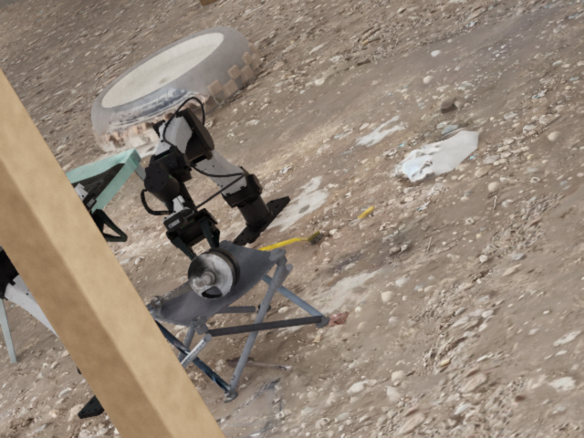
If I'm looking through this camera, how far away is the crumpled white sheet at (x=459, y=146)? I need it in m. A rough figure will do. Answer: 4.9
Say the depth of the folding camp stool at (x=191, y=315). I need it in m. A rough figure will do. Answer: 4.4
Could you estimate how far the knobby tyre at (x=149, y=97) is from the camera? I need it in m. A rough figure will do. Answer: 6.3
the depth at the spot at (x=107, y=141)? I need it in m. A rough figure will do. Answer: 6.4
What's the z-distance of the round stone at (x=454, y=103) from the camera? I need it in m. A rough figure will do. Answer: 5.2
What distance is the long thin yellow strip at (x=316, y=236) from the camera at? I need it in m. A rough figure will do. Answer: 4.8
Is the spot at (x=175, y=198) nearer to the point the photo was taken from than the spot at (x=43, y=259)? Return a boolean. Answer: False
